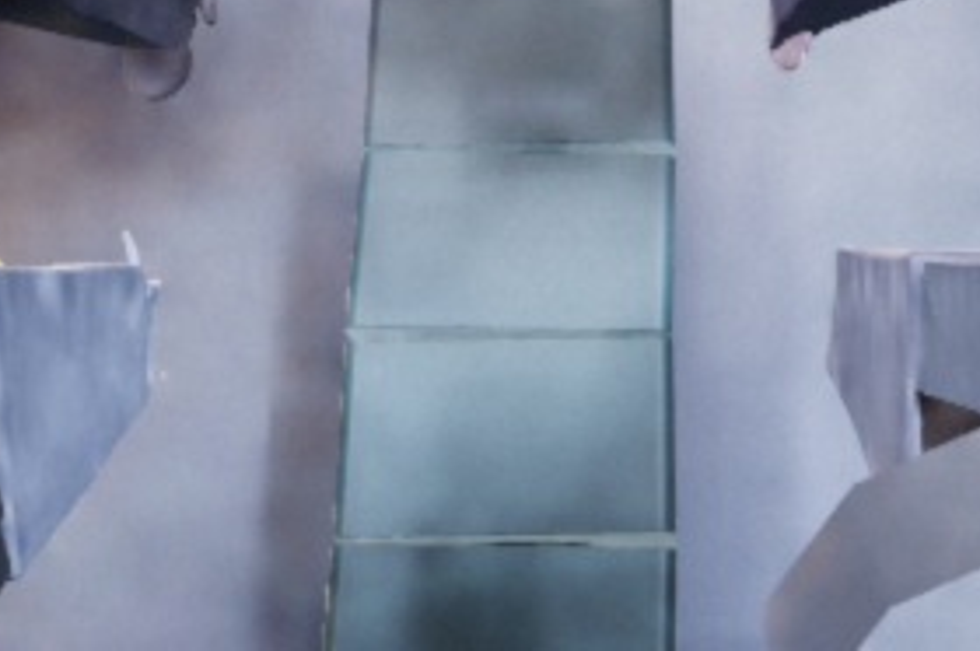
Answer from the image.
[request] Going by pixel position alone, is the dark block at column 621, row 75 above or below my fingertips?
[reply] Above.
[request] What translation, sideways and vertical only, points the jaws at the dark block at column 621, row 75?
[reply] Right 11 mm, up 20 mm.
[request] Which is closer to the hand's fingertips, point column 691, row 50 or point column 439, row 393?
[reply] Point column 439, row 393.
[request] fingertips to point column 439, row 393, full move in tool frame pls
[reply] Left 9 mm, down 13 mm, forward 19 mm.
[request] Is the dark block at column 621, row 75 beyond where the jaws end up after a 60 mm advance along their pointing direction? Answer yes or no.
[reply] No.
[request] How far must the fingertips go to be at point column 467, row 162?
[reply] 34 mm.
